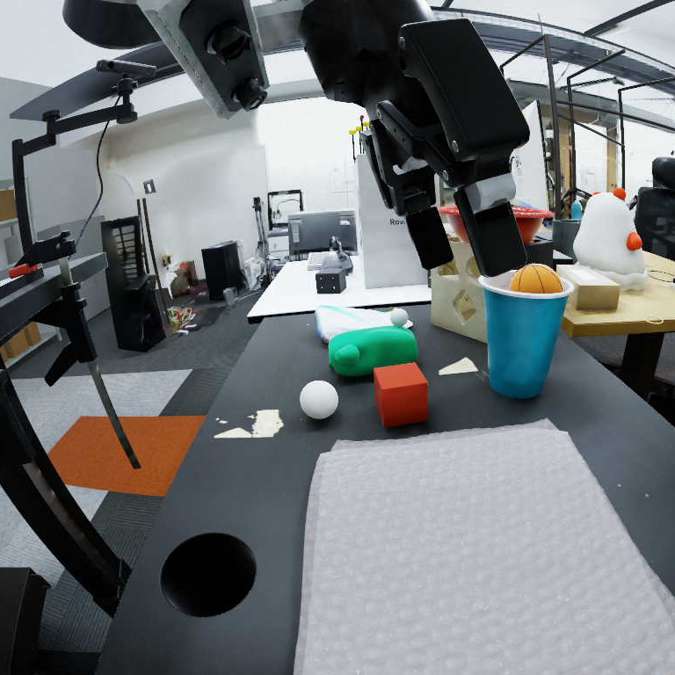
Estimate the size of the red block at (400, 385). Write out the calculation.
Physical span ≈ 6.0 cm
Edges: (397, 364), (406, 424)
Span in pixels = √((406 − 397)² + (424 − 364)²) = 61 px
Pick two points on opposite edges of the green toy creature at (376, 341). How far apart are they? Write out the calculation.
Physical span ≈ 10.8 cm
Edges: (328, 355), (412, 332)
Span in pixels = √((412 − 328)² + (355 − 332)²) = 87 px
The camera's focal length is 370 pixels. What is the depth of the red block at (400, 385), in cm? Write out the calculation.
Distance from the camera = focal length × physical span / span in pixels = 370 × 6.0 / 61 = 36.4 cm
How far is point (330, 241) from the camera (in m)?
1.30
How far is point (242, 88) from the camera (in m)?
0.17
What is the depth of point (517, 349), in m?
0.35
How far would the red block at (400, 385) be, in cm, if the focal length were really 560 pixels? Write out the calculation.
Distance from the camera = focal length × physical span / span in pixels = 560 × 6.0 / 61 = 55.1 cm
